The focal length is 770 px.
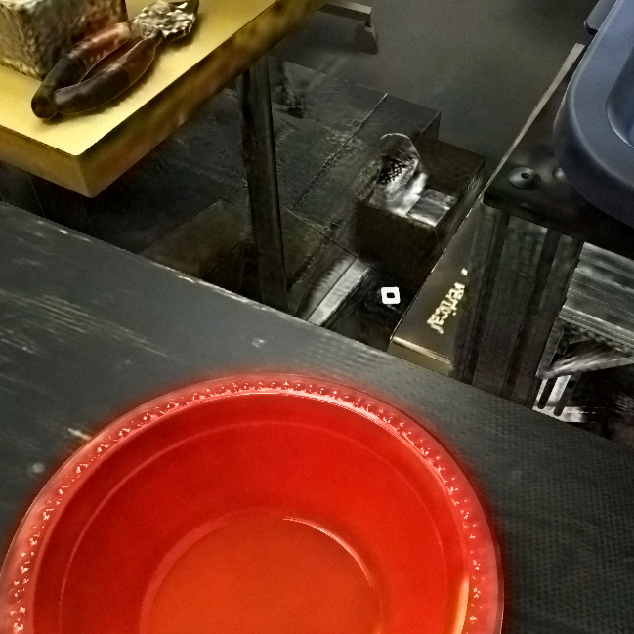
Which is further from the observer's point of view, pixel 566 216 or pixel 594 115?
pixel 566 216

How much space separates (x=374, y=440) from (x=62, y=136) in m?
0.283

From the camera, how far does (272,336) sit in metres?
0.404

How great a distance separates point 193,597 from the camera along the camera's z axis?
12.08 inches

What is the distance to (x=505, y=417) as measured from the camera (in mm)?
366

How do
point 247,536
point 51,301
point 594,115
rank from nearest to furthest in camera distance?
point 594,115 < point 247,536 < point 51,301

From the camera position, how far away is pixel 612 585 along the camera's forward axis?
0.305 meters

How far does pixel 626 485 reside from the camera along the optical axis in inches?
13.30

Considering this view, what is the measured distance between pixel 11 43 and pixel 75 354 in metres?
0.214

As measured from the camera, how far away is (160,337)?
0.405 metres

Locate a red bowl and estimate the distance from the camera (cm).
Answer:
(214, 577), 31.2 cm

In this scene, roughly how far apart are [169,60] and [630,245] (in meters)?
0.328

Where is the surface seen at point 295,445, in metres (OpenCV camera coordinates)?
(-0.009, 0.055, 0.320)

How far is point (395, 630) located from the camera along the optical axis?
0.939ft

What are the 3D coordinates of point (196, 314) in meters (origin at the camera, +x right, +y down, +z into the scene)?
(-0.062, 0.001, 0.416)

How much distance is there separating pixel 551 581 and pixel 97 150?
34.8cm

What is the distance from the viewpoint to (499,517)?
32.9 centimetres

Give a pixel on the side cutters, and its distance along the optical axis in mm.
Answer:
(53, 89), 484 mm
